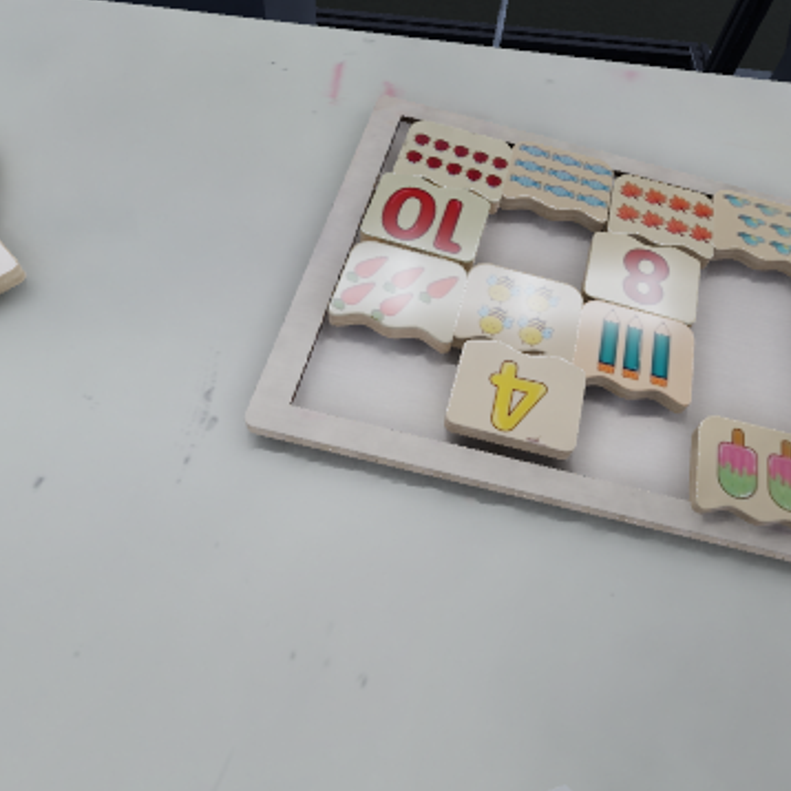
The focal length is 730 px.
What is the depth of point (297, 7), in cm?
47.5
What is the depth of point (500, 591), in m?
0.178
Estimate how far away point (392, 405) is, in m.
0.197
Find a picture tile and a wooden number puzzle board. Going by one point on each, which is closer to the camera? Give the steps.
Picture tile: pixel (383, 299), depth ~ 20.7 cm
Wooden number puzzle board: pixel (739, 323), depth ~ 23.2 cm
Depths: 20.7 < 23.2
Closer: picture tile
